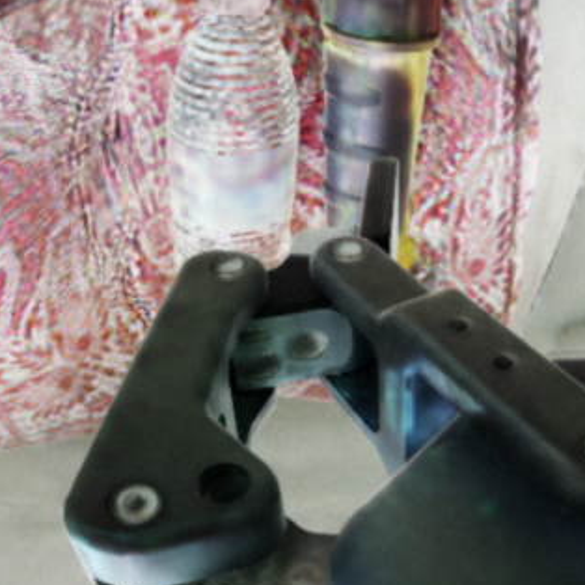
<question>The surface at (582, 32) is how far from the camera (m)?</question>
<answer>0.343 m</answer>
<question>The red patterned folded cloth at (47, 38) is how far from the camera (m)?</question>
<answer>0.283 m</answer>
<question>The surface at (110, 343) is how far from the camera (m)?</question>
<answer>0.433 m</answer>
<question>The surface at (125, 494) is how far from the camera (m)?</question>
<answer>0.078 m</answer>
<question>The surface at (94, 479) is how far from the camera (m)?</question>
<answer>0.080 m</answer>
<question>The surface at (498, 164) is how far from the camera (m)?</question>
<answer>0.377 m</answer>
